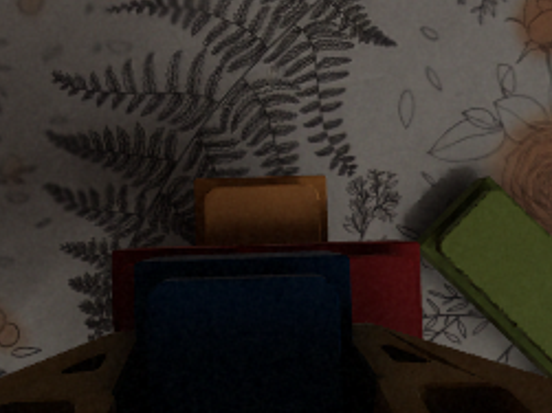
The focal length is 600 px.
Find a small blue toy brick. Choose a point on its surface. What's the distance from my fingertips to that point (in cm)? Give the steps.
Where the fingertips would meet: at (245, 354), depth ≈ 9.8 cm
Small blue toy brick: at (282, 383), depth ≈ 8.1 cm
Forward = object depth - fingertip depth = 8.1 - 9.8 = -1.7 cm
Right of the fingertips ≈ 0.5 cm
Down from the fingertips ≈ 0.0 cm
Straight-line distance = √(forward² + right² + down²) = √((-1.7)² + 0.5² + 0.0²) = 1.8 cm
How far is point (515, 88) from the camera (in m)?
0.200
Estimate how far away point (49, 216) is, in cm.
20.1
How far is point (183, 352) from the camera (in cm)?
8.1
